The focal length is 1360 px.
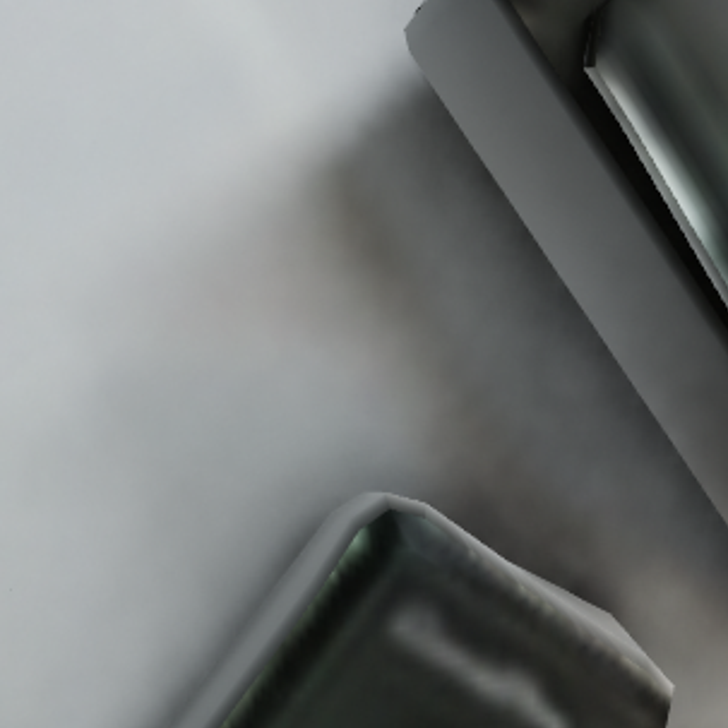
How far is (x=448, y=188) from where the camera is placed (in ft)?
0.465

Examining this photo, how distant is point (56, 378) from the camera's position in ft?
0.455

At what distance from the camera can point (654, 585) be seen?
14.8 cm

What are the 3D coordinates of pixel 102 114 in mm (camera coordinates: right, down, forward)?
(-27, -25, 137)

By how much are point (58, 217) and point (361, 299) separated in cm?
3.2

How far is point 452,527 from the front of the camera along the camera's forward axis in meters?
0.126

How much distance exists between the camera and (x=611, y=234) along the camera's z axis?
0.320 feet

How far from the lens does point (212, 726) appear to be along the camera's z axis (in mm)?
124

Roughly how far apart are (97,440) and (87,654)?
2.3 cm

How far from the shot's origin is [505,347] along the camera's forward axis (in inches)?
5.67

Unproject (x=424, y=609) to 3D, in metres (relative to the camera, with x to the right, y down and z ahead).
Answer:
(0.005, 0.022, 0.122)

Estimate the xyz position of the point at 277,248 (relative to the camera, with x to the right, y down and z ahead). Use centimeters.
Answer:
(-0.9, -1.2, 14.0)

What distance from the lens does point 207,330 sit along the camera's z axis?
14.0 cm

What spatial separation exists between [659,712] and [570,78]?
6.5cm

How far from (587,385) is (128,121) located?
0.180 ft

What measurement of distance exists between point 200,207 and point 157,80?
0.013 m

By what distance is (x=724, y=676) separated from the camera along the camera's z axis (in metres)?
0.150
